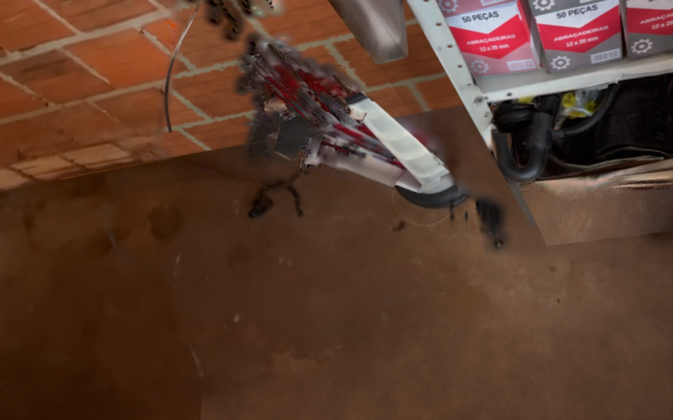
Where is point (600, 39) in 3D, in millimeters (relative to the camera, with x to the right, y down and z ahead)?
(326, -212, 874)

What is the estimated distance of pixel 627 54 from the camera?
35.61 inches

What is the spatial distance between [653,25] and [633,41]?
34mm

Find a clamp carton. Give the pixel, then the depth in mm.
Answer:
(560, 36), 868 mm

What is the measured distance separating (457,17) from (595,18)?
160 mm

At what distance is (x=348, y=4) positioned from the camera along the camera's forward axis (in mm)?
683

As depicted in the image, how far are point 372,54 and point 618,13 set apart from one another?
0.30m

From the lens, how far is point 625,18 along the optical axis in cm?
84.4

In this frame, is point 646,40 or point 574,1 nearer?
point 574,1

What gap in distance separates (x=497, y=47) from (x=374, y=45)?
24.2 cm

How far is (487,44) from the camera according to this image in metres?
0.91

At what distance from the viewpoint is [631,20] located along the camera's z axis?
0.83m

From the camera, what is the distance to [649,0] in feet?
2.62

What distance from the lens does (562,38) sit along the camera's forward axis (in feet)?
2.86

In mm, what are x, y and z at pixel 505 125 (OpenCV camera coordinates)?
(243, -122, 1017)

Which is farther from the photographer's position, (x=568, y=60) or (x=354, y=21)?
(x=568, y=60)

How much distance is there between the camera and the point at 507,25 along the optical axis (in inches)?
34.31

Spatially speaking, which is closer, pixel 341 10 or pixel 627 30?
pixel 341 10
